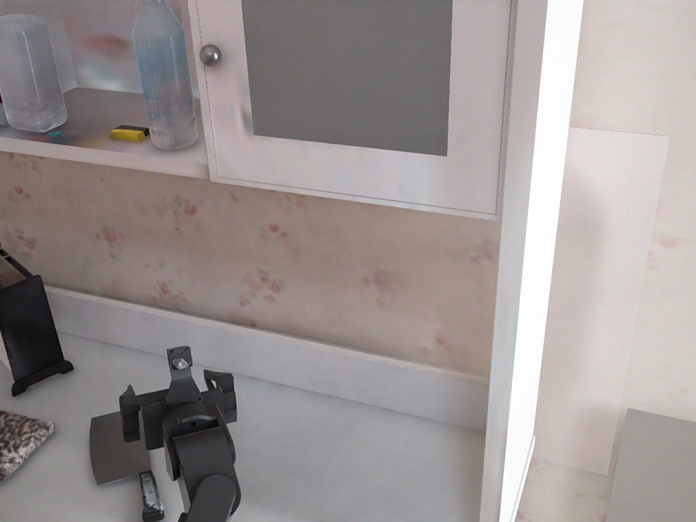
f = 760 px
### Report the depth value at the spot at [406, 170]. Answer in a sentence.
The spot at [406, 170] has a depth from the camera of 31.8 inches.

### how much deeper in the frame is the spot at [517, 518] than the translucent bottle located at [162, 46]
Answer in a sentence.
How much farther the spot at [517, 518] is than the translucent bottle located at [162, 46] from the camera: 17.8 inches.

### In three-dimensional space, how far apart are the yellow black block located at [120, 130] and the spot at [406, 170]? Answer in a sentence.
The distance of the yellow black block located at [120, 130] from the spot at [406, 170] is about 16.9 inches.

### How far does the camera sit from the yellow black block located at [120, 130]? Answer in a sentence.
The yellow black block located at [120, 130] is at a depth of 40.0 inches.

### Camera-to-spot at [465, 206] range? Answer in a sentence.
The z-distance from the camera to the spot at [465, 206] is 31.5 inches.

